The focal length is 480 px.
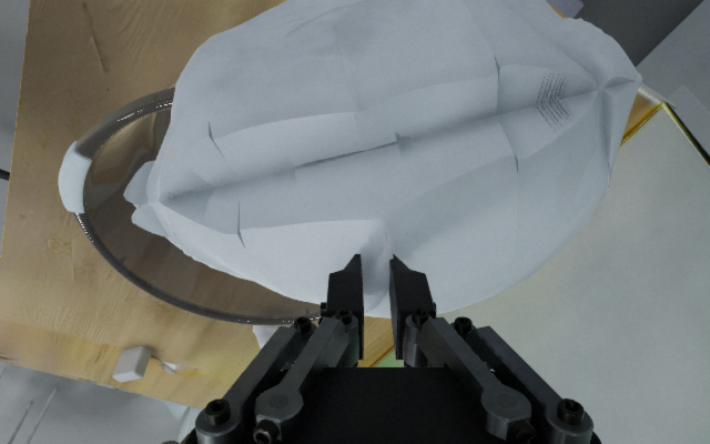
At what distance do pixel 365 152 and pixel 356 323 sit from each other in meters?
0.113

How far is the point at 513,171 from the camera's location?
8.82 inches

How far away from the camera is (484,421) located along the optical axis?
0.109 m

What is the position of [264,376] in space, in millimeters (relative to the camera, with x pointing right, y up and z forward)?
(-22, -38, 119)

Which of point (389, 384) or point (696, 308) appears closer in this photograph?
point (389, 384)

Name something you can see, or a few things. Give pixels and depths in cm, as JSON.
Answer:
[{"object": "white charger", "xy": [135, 367], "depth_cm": 98.3}]

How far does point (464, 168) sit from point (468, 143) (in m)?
0.018

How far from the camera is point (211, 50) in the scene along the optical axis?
29.1 centimetres

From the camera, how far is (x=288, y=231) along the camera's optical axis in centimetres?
22.0

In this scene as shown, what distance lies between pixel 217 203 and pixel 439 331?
0.494 ft

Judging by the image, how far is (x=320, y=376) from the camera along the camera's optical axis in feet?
0.414

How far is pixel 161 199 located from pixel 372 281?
12.9 cm

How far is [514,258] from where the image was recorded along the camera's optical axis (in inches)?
10.60

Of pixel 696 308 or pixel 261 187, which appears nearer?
pixel 261 187

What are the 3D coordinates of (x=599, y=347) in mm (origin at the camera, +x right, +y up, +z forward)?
(289, -149, 567)

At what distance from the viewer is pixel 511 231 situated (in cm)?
24.9

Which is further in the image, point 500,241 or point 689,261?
point 689,261

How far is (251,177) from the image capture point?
255 millimetres
